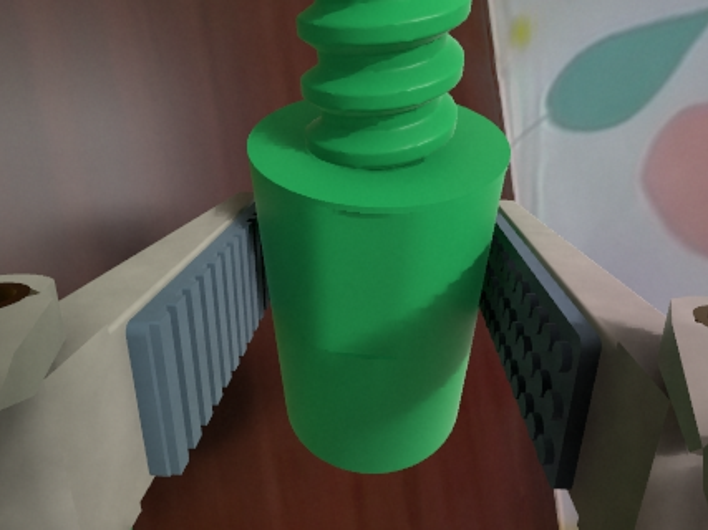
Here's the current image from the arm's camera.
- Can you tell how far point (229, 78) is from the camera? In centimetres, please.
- It's 20.2 cm away.
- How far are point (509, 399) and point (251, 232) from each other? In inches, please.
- Close to 10.3 in.
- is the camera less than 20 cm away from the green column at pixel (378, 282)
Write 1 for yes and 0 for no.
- 1
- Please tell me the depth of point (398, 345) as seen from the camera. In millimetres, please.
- It's 83 mm away.
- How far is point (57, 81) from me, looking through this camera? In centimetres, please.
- Approximately 16.8 cm.
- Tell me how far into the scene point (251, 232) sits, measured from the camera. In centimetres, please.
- Point (251, 232) sits about 8.3 cm away.
